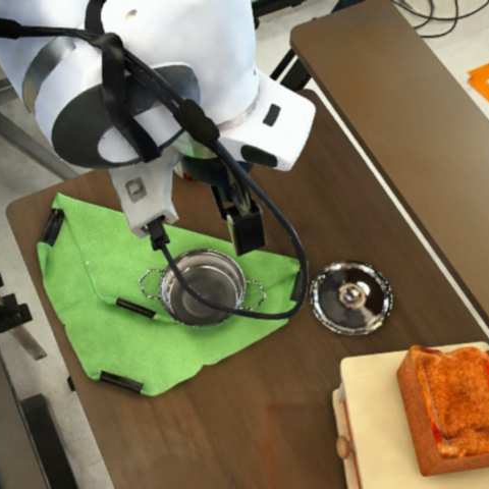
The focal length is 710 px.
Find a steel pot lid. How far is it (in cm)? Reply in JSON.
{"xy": [338, 286], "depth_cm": 85.2}
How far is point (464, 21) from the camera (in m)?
2.041
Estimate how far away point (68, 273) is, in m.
0.852
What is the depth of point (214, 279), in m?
0.849
